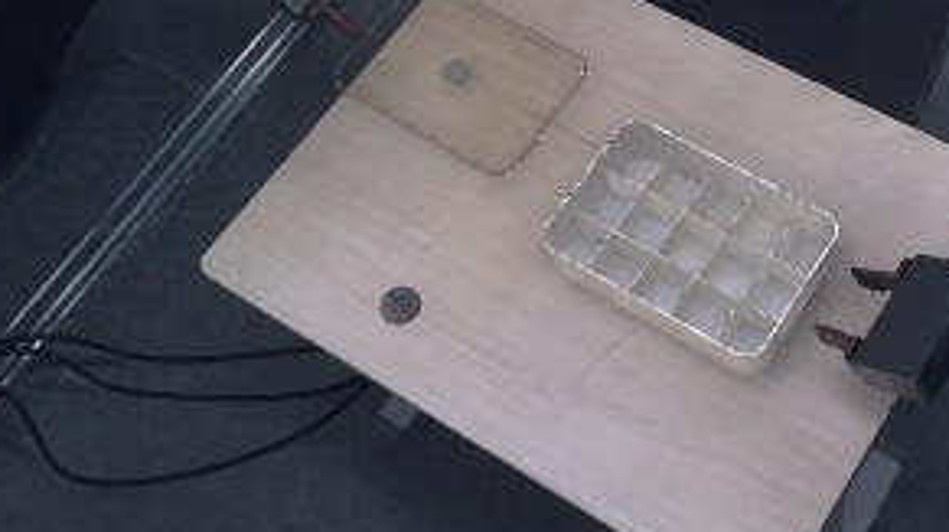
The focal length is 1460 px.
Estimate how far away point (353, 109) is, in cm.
186.5
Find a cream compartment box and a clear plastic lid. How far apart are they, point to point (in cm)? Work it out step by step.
Cream compartment box: at (640, 246), depth: about 167.8 cm
Clear plastic lid: at (500, 73), depth: about 186.3 cm
Gap in the image plane: about 27.9 cm
Depth gap = 186.3 - 167.8 = 18.5 cm
Straight-line distance = sqrt(gap in the image plane^2 + depth gap^2) = sqrt(27.9^2 + 18.5^2) = 33.5 cm
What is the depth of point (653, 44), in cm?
188.2
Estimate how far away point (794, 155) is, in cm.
178.2
